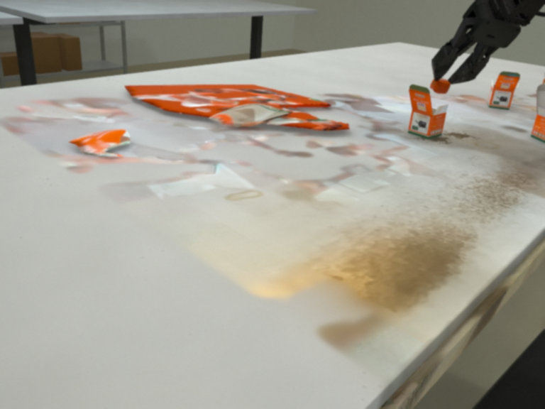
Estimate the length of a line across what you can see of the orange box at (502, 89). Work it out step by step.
True size: about 5.3 cm
Edge pixels: (491, 87), (513, 92)
Apparent size = sqrt((513 - 491)^2 + (92 - 87)^2) = 23 px
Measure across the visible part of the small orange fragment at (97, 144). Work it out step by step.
True size: about 8.1 cm
Edge pixels: (78, 146), (129, 142)
Apparent size = sqrt((129 - 78)^2 + (146 - 142)^2) = 51 px
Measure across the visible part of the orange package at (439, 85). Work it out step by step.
True size: about 3.8 cm
Edge pixels: (430, 85), (450, 85)
Apparent size = 450 - 430 = 20 px
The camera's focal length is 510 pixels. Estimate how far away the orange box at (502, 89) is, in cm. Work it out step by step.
Depth = focal length * true size / apparent size = 510 * 5.3 / 23 = 117.5 cm
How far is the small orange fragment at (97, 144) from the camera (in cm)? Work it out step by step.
Depth = focal length * true size / apparent size = 510 * 8.1 / 51 = 81.0 cm
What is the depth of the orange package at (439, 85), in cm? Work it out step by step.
Depth = focal length * true size / apparent size = 510 * 3.8 / 20 = 96.9 cm
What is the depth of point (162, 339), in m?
0.430
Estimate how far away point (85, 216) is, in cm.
61.8
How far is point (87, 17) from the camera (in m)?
2.446
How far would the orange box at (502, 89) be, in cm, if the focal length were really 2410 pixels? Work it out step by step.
Depth = focal length * true size / apparent size = 2410 * 5.3 / 23 = 555.3 cm
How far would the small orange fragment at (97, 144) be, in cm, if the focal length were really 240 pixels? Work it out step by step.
Depth = focal length * true size / apparent size = 240 * 8.1 / 51 = 38.1 cm
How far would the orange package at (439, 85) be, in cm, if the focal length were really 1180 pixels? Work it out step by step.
Depth = focal length * true size / apparent size = 1180 * 3.8 / 20 = 224.2 cm
